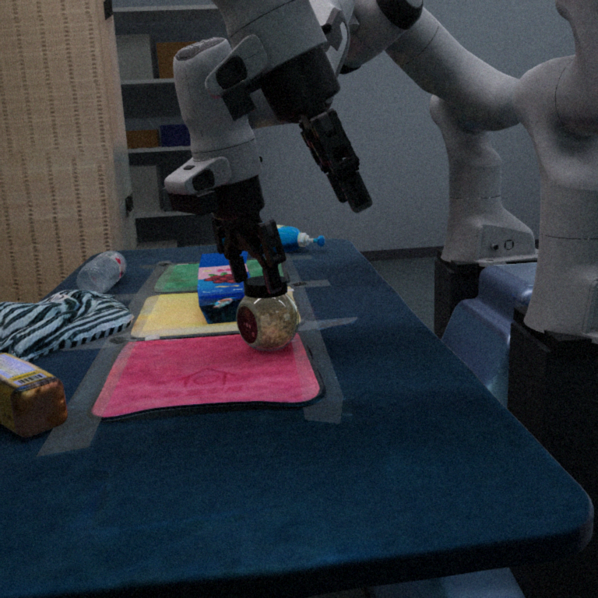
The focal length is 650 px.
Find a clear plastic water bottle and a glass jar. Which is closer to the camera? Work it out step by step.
Clear plastic water bottle: at (112, 269), depth ~ 135.4 cm
Glass jar: at (276, 323), depth ~ 92.5 cm
Comparison: 92.5 < 135.4
Closer to the camera: glass jar
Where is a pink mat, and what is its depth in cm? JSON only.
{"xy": [213, 385], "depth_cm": 83.8}
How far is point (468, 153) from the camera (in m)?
1.370
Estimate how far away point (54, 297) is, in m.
1.216
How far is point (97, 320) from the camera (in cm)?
107.8
